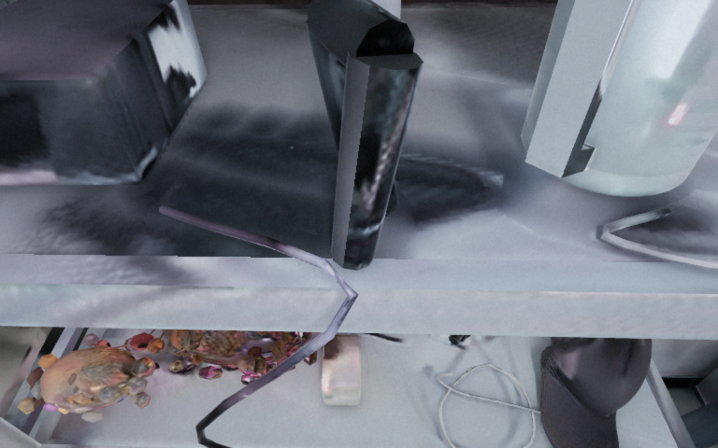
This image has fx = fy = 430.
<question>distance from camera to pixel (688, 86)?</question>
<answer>Around 11.1 in</answer>
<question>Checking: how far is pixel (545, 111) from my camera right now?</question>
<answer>Around 11.1 in</answer>
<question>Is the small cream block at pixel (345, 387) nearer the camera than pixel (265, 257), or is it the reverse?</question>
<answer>Pixel (265, 257)</answer>
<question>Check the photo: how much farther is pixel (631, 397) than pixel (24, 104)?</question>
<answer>Around 10.9 in</answer>
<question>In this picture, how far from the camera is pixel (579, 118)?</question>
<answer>Around 10.5 in</answer>
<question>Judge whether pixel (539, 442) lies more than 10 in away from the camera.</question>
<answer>Yes</answer>
